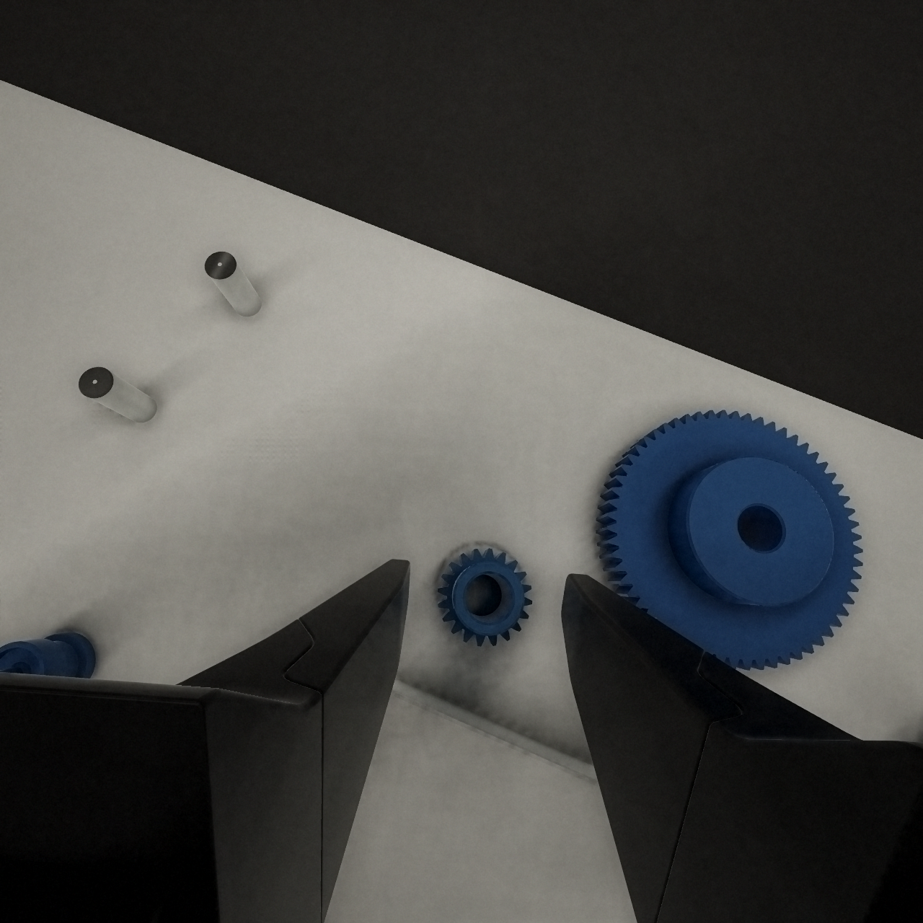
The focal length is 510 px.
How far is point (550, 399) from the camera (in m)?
0.14
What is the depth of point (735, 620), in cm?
12.0
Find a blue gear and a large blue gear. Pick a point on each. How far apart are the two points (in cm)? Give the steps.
Blue gear: pixel (470, 624), depth ≈ 10.8 cm
Large blue gear: pixel (782, 556), depth ≈ 11.3 cm
Offset in the image plane ≈ 7.0 cm
Depth offset = 11.3 - 10.8 = 0.5 cm
Straight-line distance = sqrt(offset in the image plane^2 + depth offset^2) = sqrt(7.0^2 + 0.5^2) = 7.0 cm
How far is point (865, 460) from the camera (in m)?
0.14
